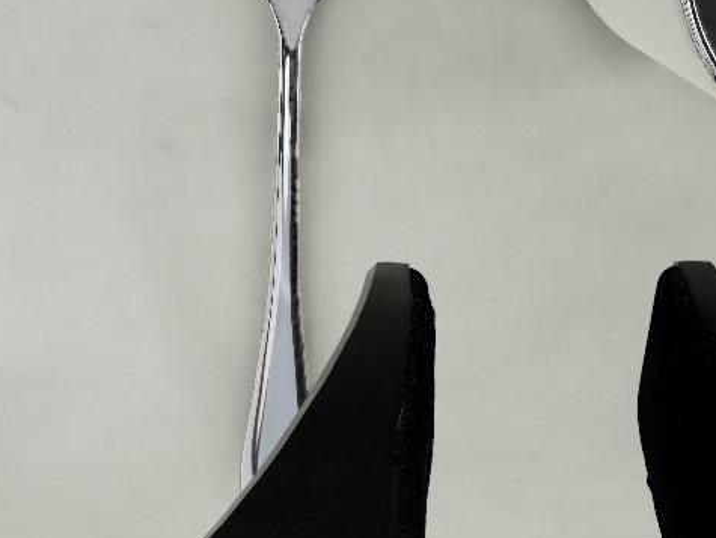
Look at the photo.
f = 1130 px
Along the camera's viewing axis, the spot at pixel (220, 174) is 0.246 metres out.
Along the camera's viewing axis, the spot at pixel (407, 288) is 0.105 metres out.
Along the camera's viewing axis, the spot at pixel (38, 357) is 0.260 metres out.
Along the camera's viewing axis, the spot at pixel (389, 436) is 0.084 metres out.
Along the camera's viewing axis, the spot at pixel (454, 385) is 0.269 metres out.
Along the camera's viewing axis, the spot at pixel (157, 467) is 0.273 metres out.
